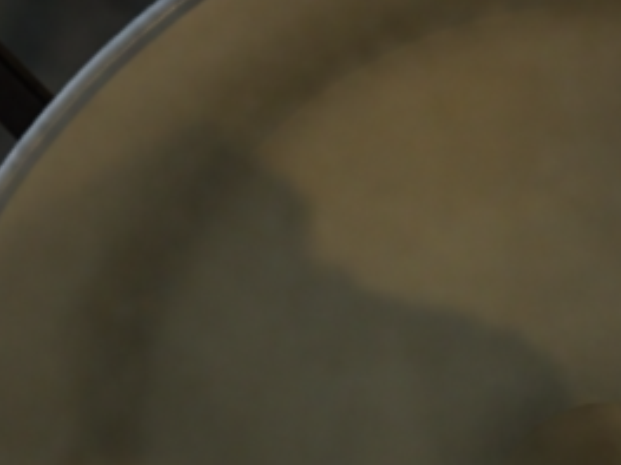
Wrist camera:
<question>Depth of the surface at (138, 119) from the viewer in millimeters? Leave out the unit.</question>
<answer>204</answer>
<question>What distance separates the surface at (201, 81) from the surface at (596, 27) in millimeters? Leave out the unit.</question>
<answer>56</answer>
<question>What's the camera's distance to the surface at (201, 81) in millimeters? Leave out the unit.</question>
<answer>212</answer>
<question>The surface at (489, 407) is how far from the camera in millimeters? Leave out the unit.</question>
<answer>237</answer>
